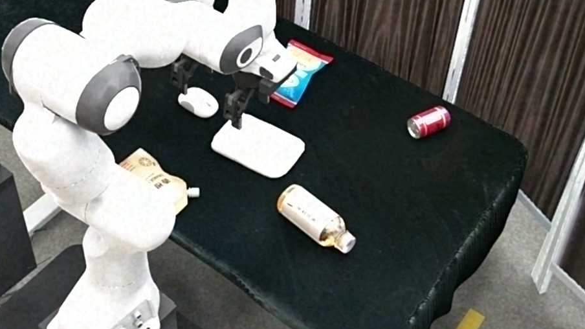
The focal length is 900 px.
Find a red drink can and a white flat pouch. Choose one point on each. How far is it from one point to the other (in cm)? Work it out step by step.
Red drink can: pixel (428, 117), depth ≈ 210.3 cm
White flat pouch: pixel (252, 150), depth ≈ 205.4 cm
Difference in the image plane ≈ 41.5 cm
Depth difference = 210.3 - 205.4 = 4.9 cm
Total distance = √(difference in the image plane² + depth difference²) = √(41.5² + 4.9²) = 41.8 cm
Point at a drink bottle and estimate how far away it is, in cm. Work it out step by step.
Pixel: (316, 212)
Edge pixels: (282, 193), (340, 238)
Size in pixels = √((340 - 282)² + (238 - 193)²) = 73 px
Real size ≈ 15.5 cm
Distance = focal length · real size / size in pixels = 900 · 15.5 / 73 = 191.1 cm
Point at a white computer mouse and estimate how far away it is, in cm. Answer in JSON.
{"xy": [201, 107], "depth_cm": 213.8}
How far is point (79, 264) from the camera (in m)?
2.500
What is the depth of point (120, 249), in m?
1.513
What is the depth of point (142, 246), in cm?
147.3
